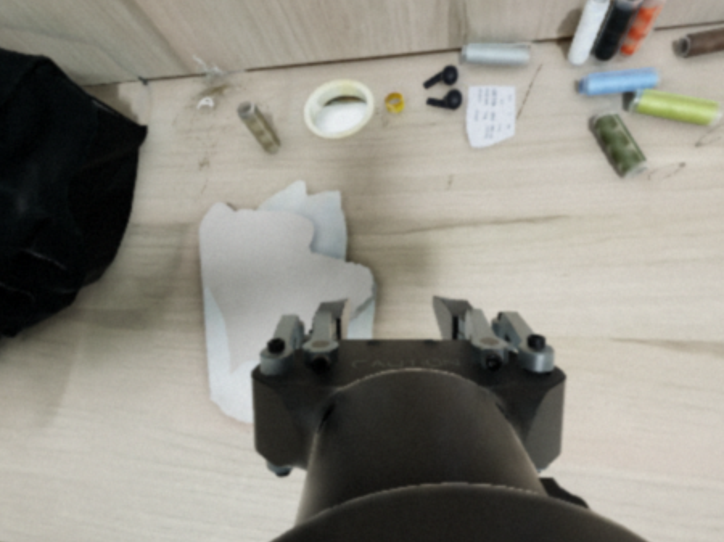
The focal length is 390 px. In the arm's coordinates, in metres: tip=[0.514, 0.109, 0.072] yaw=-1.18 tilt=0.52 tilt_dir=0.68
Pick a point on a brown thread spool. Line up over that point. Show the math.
Brown thread spool: pixel (699, 42)
Going straight down, the gripper lands at: (405, 324)
Gap right in the picture: about 0.257 m
Gap up in the picture: about 0.221 m
Picture right, in the arm's axes = (cos(yaw), sin(yaw)) = (cos(-1.18), sin(-1.18)) = (0.381, -0.925)
Picture up, in the arm's axes = (-sin(yaw), cos(yaw)) = (0.925, 0.381)
Move = gap right * picture right + gap up * picture up = 0.257 * (0.381, -0.925) + 0.221 * (0.925, 0.381) = (0.302, -0.154) m
New position = tip + move = (0.514, 0.109) + (0.302, -0.154) = (0.816, -0.045) m
Length of the move = sqrt(0.302^2 + (-0.154)^2) = 0.339 m
Lined up before the move (within 0.02 m)? 0.339 >= 0.02, so no
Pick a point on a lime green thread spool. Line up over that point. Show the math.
Lime green thread spool: pixel (678, 110)
Going straight down, the gripper lands at: (405, 324)
Gap right in the picture: about 0.225 m
Gap up in the picture: about 0.158 m
Picture right, in the arm's axes = (cos(yaw), sin(yaw)) = (cos(-1.18), sin(-1.18)) = (0.381, -0.925)
Picture up, in the arm's axes = (-sin(yaw), cos(yaw)) = (0.925, 0.381)
Move = gap right * picture right + gap up * picture up = 0.225 * (0.381, -0.925) + 0.158 * (0.925, 0.381) = (0.232, -0.148) m
New position = tip + move = (0.514, 0.109) + (0.232, -0.148) = (0.746, -0.039) m
Length of the move = sqrt(0.232^2 + (-0.148)^2) = 0.275 m
Lined up before the move (within 0.02 m)? 0.275 >= 0.02, so no
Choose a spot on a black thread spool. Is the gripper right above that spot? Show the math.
Black thread spool: pixel (618, 26)
Going straight down, the gripper lands at: (405, 324)
Gap right in the picture: about 0.189 m
Gap up in the picture: about 0.230 m
Picture right, in the arm's axes = (cos(yaw), sin(yaw)) = (cos(-1.18), sin(-1.18)) = (0.381, -0.925)
Picture up, in the arm's axes = (-sin(yaw), cos(yaw)) = (0.925, 0.381)
Move = gap right * picture right + gap up * picture up = 0.189 * (0.381, -0.925) + 0.230 * (0.925, 0.381) = (0.285, -0.087) m
New position = tip + move = (0.514, 0.109) + (0.285, -0.087) = (0.799, 0.022) m
Length of the move = sqrt(0.285^2 + (-0.087)^2) = 0.298 m
Lined up (within 0.02 m)? 0.298 >= 0.02, so no
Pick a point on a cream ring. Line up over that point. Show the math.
Cream ring: pixel (351, 87)
Going straight down, the gripper lands at: (405, 324)
Gap right in the picture: about -0.047 m
Gap up in the picture: about 0.246 m
Picture right, in the arm's axes = (cos(yaw), sin(yaw)) = (cos(-1.18), sin(-1.18)) = (0.381, -0.925)
Picture up, in the arm's axes = (-sin(yaw), cos(yaw)) = (0.925, 0.381)
Move = gap right * picture right + gap up * picture up = -0.047 * (0.381, -0.925) + 0.246 * (0.925, 0.381) = (0.210, 0.137) m
New position = tip + move = (0.514, 0.109) + (0.210, 0.137) = (0.724, 0.246) m
Length of the move = sqrt(0.210^2 + 0.137^2) = 0.251 m
Lined up before the move (within 0.02 m)? 0.251 >= 0.02, so no
